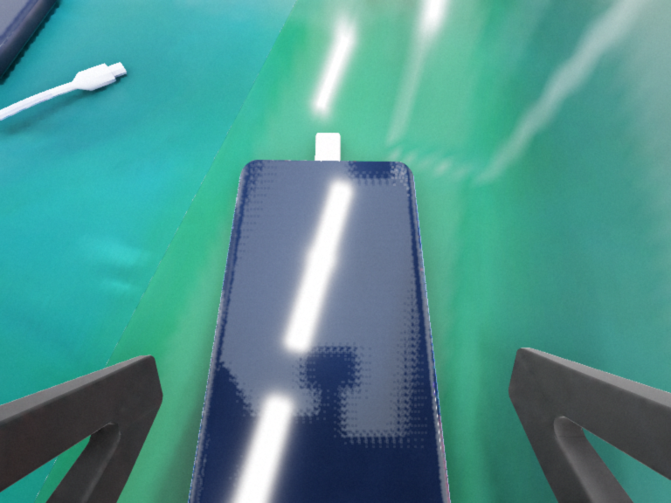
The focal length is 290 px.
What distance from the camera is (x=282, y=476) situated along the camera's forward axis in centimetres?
8.3

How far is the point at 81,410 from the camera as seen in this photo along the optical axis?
0.171ft

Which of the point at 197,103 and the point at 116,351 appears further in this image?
the point at 197,103

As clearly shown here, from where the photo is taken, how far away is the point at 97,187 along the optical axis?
12.9 centimetres

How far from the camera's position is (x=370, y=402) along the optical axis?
0.298ft

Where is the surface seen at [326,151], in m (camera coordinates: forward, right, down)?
(0.130, -0.004, -0.044)

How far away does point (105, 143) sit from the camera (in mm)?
139

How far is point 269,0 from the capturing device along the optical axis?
18.3 cm

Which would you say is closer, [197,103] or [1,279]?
[1,279]

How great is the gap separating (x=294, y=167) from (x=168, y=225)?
0.058 m

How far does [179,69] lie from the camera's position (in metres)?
0.158

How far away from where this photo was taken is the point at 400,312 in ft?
0.333

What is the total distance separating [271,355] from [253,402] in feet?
0.046

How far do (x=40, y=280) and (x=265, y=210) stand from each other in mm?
90

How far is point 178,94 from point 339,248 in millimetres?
121

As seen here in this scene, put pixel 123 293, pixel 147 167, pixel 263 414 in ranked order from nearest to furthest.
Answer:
pixel 263 414
pixel 123 293
pixel 147 167

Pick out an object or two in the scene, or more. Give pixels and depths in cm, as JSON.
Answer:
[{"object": "phone", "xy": [314, 258], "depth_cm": 10.9}, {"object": "white charging cable", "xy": [93, 79], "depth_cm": 14.6}]

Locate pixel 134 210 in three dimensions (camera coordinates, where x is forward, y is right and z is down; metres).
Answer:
(0.125, -0.086, -0.018)
